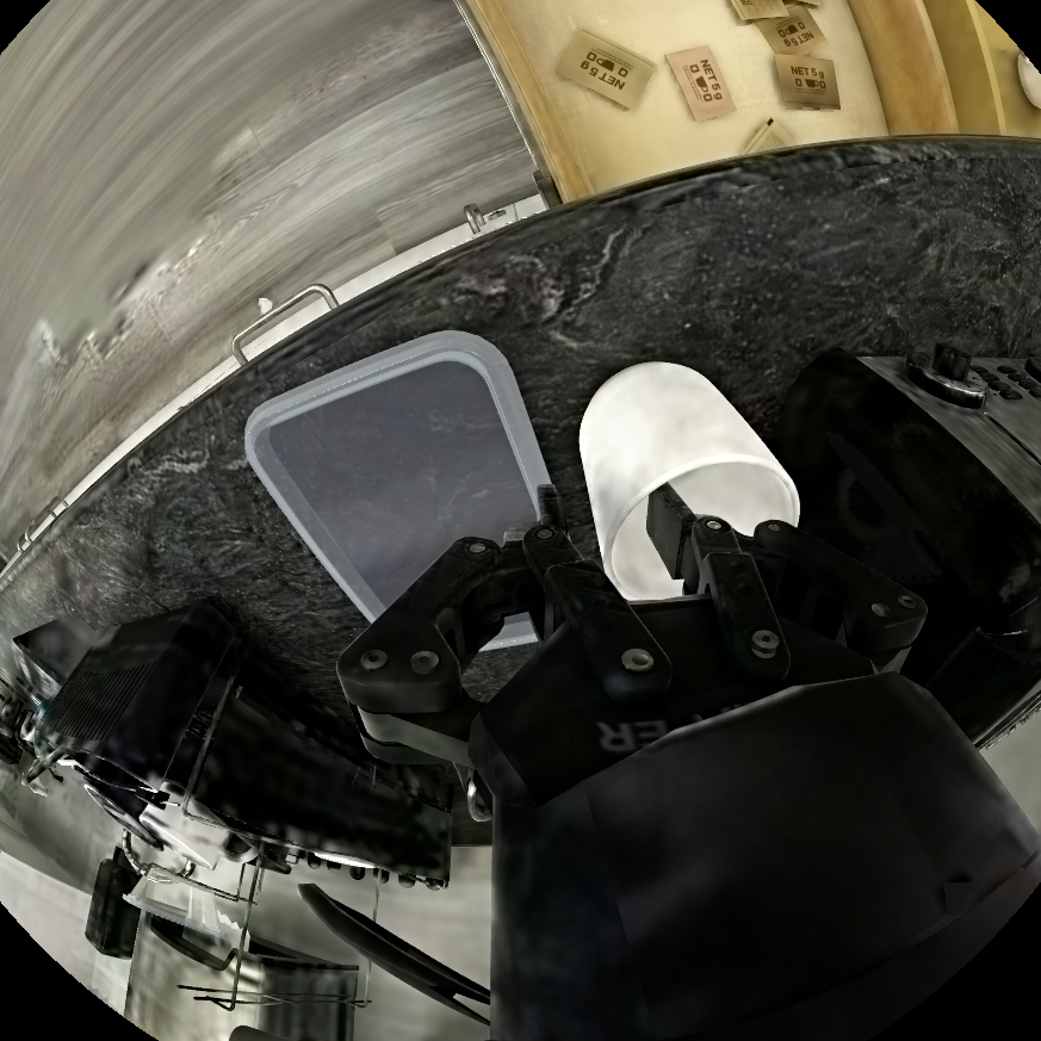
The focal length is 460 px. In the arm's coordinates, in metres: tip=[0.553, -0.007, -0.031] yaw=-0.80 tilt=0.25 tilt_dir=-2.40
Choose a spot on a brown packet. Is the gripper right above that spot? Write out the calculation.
Brown packet: at (748, 14)
Spot straight below the gripper: (582, 426)
Gap right in the image ≈ 0.150 m
Gap up in the image ≈ 0.281 m
Image right, in the arm's axes = (cos(yaw), sin(yaw)) = (cos(-0.80), sin(-0.80)) = (0.697, -0.717)
Image up, in the arm's axes = (-sin(yaw), cos(yaw)) = (0.717, 0.697)
Move = gap right × image right + gap up × image up = 0.150 × (0.697, -0.717) + 0.281 × (0.717, 0.697) = (0.306, 0.088) m
Target = tip + move = (0.553, -0.007) + (0.306, 0.088) = (0.859, 0.081) m
Length of the move = √(0.306² + 0.088²) = 0.318 m
Lined up (within 0.02 m)? 0.318 ≥ 0.02, so no
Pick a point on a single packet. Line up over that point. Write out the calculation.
Single packet: at (599, 64)
Spot straight below the gripper: (582, 426)
Gap right in the image ≈ 0.033 m
Gap up in the image ≈ 0.212 m
Image right, in the arm's axes = (cos(yaw), sin(yaw)) = (cos(-0.80), sin(-0.80)) = (0.697, -0.717)
Image up, in the arm's axes = (-sin(yaw), cos(yaw)) = (0.717, 0.697)
Move = gap right × image right + gap up × image up = 0.033 × (0.697, -0.717) + 0.212 × (0.717, 0.697) = (0.175, 0.124) m
Target = tip + move = (0.553, -0.007) + (0.175, 0.124) = (0.728, 0.117) m
Length of the move = √(0.175² + 0.124²) = 0.214 m
Already lined up (within 0.02 m)? 0.214 ≥ 0.02, so no
